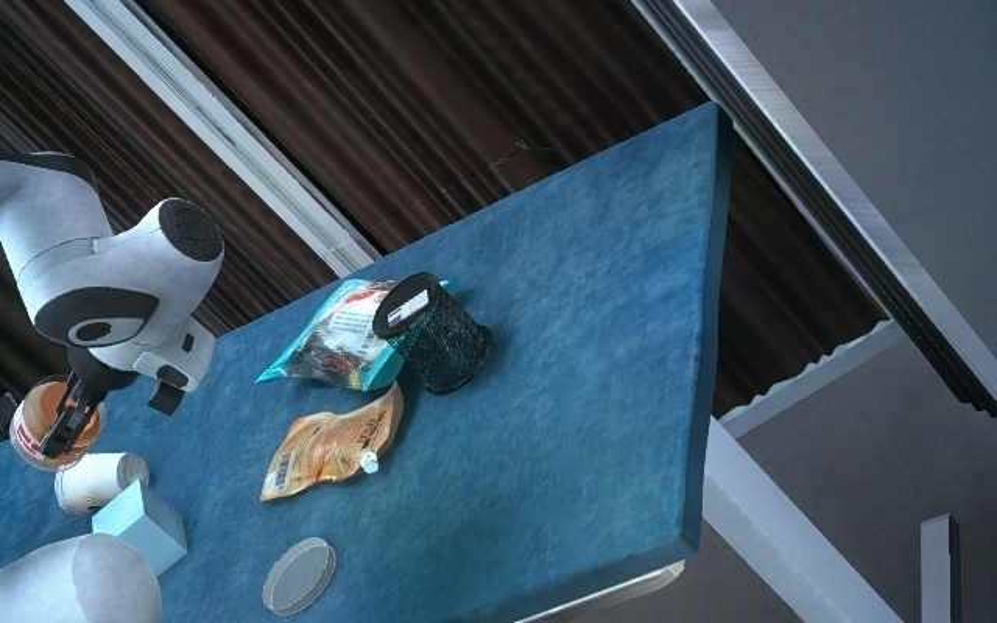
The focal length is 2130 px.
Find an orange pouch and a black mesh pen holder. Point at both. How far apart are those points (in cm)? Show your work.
Orange pouch: pixel (332, 452), depth ≈ 217.6 cm
Black mesh pen holder: pixel (424, 285), depth ≈ 212.5 cm
Difference across the image ≈ 19.5 cm
Depth difference = 217.6 − 212.5 = 5.1 cm
Total distance = √(difference across the image² + depth difference²) = √(19.5² + 5.1²) = 20.2 cm
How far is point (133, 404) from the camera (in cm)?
257.8
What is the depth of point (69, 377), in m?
2.07
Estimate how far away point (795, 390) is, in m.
2.78
